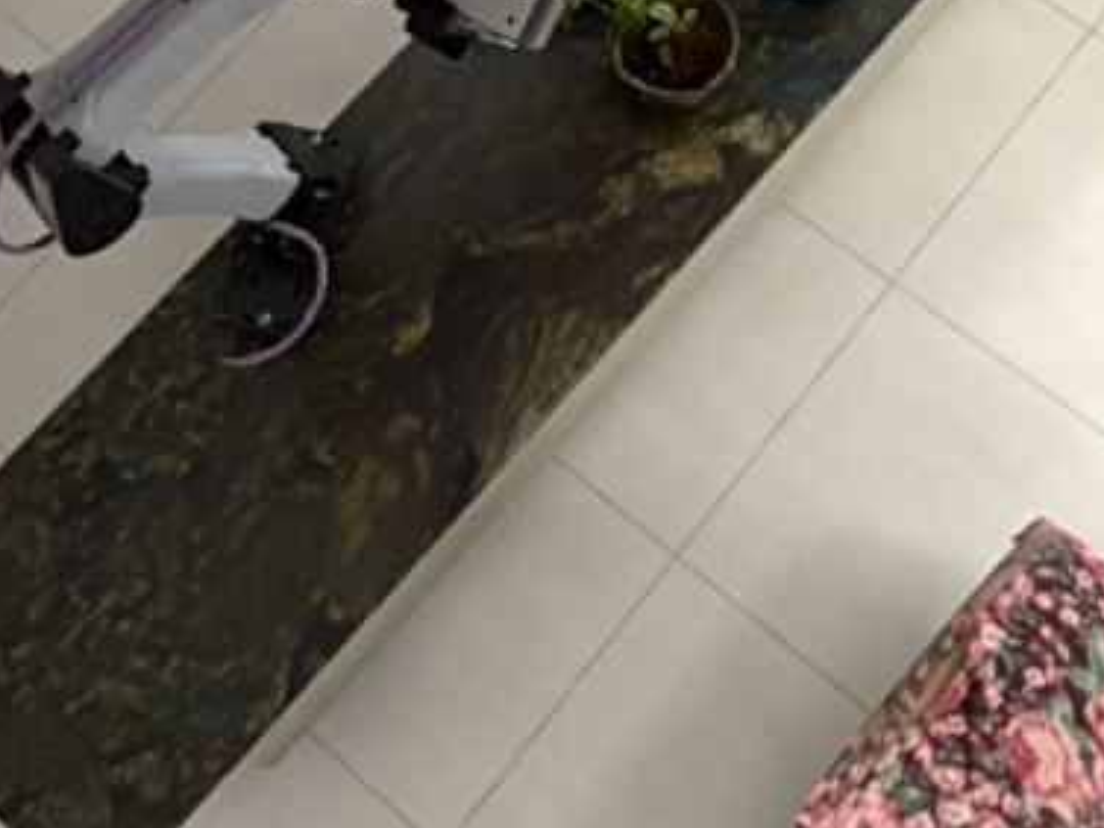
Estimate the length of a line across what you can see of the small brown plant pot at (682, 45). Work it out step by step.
Actual span: about 11.9 cm
Edge pixels: (604, 30), (736, 30)
Span in pixels = 736 - 604 = 132 px
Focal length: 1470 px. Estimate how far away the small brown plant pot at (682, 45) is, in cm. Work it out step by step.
Distance = focal length * actual span / span in pixels = 1470 * 11.9 / 132 = 132.5 cm
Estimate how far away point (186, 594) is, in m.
1.290
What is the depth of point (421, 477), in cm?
130.1
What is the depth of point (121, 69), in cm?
92.6
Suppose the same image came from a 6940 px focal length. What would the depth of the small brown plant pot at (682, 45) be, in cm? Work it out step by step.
Distance = focal length * actual span / span in pixels = 6940 * 11.9 / 132 = 625.7 cm
